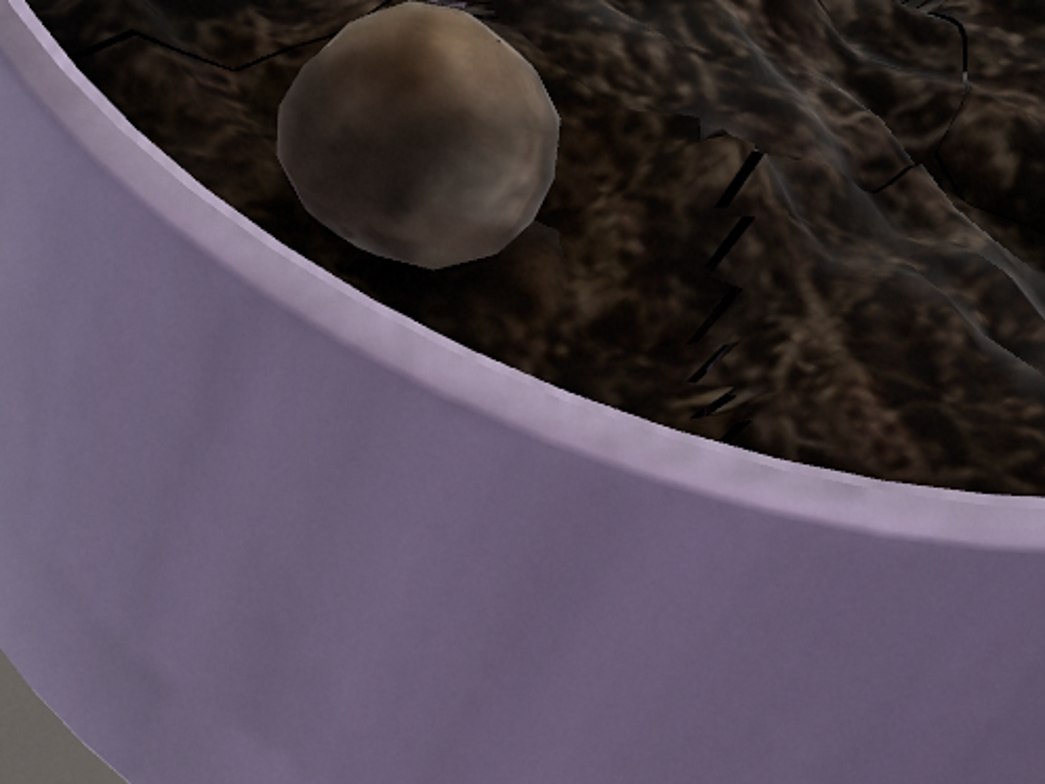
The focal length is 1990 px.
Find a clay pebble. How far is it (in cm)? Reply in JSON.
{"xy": [429, 116], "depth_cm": 15.0}
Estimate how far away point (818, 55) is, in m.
0.196
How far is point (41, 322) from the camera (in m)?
0.159
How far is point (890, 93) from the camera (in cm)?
19.5
